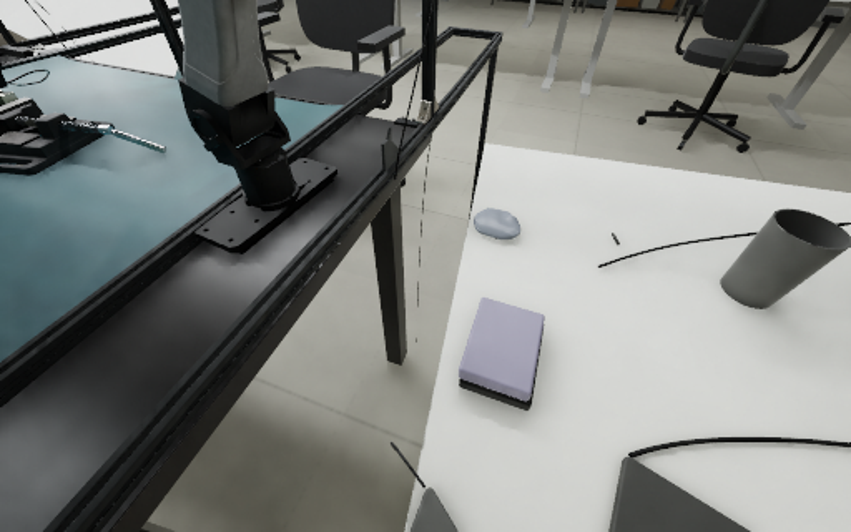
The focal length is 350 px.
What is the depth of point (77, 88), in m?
0.763
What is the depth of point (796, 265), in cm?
34.2
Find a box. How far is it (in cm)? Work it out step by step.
Pixel: (494, 361)
Edge pixels: (491, 398), (518, 307)
Span in pixels = √((518 - 491)² + (398 - 307)²) = 95 px
True span ≈ 9.3 cm
Distance from the camera = focal length × true span / span in pixels = 350 × 9.3 / 95 = 34.3 cm
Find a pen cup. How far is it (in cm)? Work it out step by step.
Pixel: (787, 240)
Edge pixels: (761, 229), (801, 282)
Span in pixels = √((801 - 761)² + (282 - 229)²) = 66 px
True span ≈ 6.4 cm
Distance from the camera = focal length × true span / span in pixels = 350 × 6.4 / 66 = 33.9 cm
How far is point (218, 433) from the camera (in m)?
0.971
